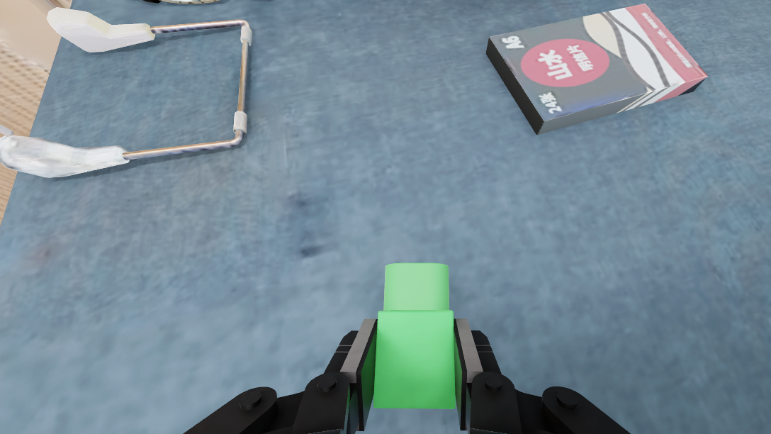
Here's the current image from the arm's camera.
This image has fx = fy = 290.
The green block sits 11 centimetres from the camera.
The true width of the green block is 3 centimetres.
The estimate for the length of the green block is 6 centimetres.
